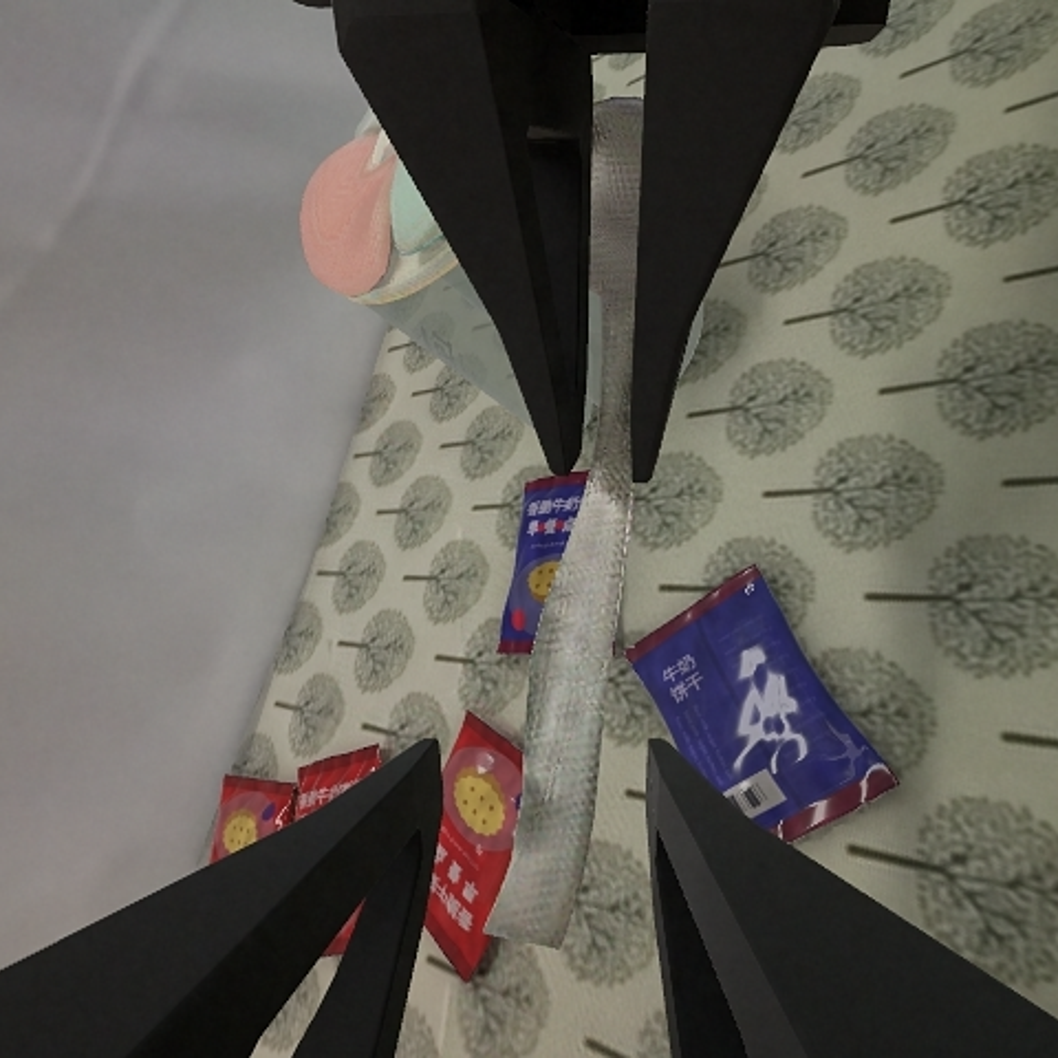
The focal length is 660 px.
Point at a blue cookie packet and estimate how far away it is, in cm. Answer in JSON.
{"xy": [713, 691], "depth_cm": 25.6}
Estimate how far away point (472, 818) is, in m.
0.30
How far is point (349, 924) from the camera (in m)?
0.32
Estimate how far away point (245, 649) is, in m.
0.44
